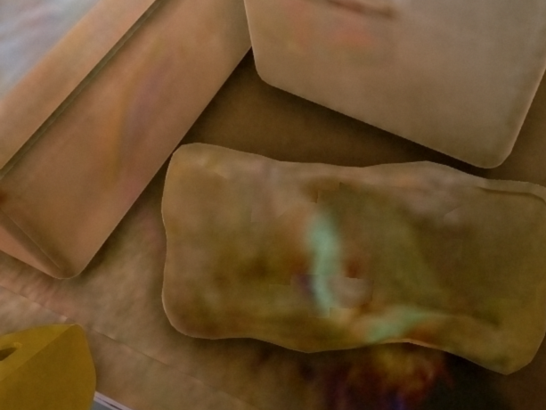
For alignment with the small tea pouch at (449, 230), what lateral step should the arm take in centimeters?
That's 1.6 centimetres right.
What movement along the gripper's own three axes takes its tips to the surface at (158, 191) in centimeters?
Travel 3.9 centimetres left, 0.4 centimetres up and 3.9 centimetres forward.
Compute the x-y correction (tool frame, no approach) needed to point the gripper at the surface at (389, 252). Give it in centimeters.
Correction is 0.7 centimetres right and 1.0 centimetres up.
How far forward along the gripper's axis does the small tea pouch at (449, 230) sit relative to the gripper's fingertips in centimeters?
I'd say 1.1 centimetres.
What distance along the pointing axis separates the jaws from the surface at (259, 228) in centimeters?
1.3 centimetres.
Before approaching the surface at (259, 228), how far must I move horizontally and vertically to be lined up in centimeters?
Adjust 1.4 centimetres left and 1.4 centimetres up.
